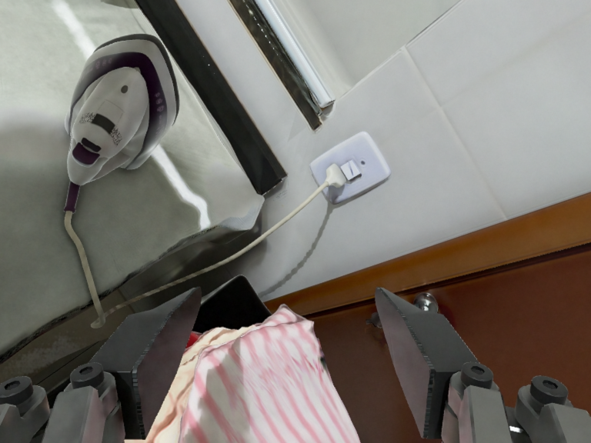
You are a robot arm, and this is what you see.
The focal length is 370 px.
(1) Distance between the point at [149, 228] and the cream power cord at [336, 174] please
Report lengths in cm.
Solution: 28.3 centimetres
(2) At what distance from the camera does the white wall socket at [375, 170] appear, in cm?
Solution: 53.3 centimetres
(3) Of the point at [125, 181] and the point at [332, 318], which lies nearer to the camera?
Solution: The point at [125, 181]
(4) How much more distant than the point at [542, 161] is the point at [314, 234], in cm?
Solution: 24.8 centimetres
